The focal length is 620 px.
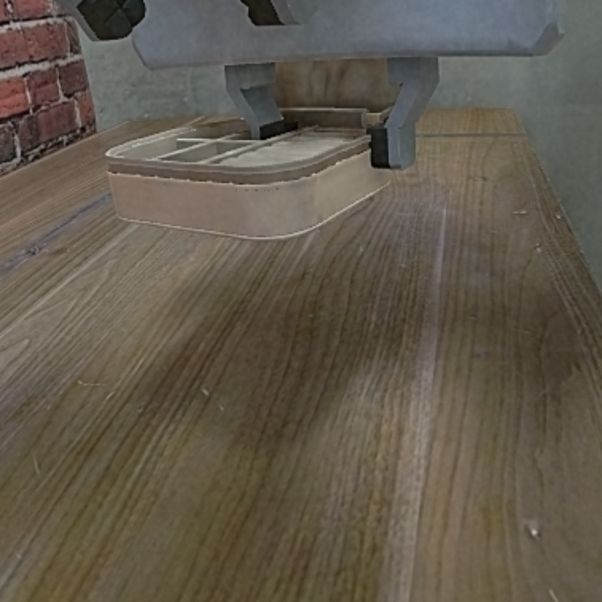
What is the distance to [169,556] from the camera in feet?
0.733

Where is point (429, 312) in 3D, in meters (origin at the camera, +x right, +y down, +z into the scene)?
(0.078, 0.008, 0.376)

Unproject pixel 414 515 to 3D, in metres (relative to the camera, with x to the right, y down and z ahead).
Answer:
(0.043, 0.085, 0.232)

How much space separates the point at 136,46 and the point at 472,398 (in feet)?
0.781

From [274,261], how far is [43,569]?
0.977ft

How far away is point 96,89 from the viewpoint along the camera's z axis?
1.138m

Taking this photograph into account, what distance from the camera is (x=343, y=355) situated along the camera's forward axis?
0.343 metres

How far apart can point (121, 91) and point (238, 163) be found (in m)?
1.023

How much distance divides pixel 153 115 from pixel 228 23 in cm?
95.2

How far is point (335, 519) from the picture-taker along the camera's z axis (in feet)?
0.771

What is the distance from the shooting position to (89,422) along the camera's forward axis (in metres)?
0.303

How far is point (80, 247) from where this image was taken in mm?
532

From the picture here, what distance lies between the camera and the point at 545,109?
95.3 cm

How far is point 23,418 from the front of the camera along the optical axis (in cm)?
30.8

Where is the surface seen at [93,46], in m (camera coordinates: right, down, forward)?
(-0.417, -0.485, 1.099)

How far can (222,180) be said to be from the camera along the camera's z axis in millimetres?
211
